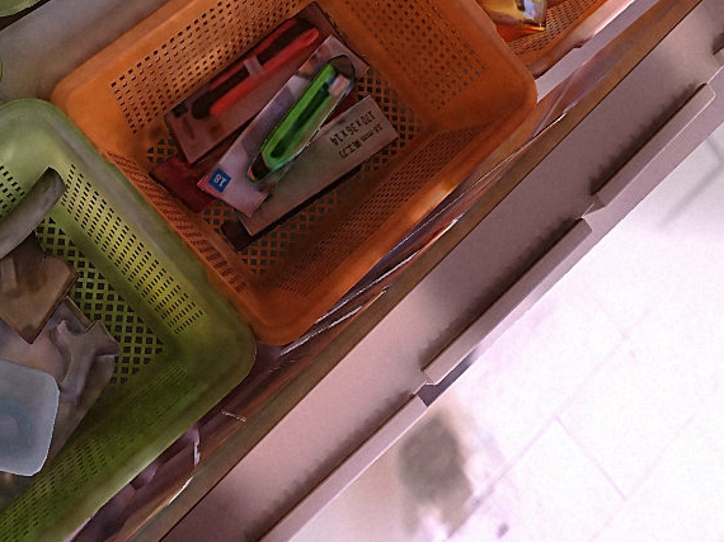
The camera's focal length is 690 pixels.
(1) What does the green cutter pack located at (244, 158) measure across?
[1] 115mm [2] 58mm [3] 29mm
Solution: 2
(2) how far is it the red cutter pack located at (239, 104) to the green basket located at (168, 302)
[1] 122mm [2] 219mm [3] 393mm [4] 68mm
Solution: 2
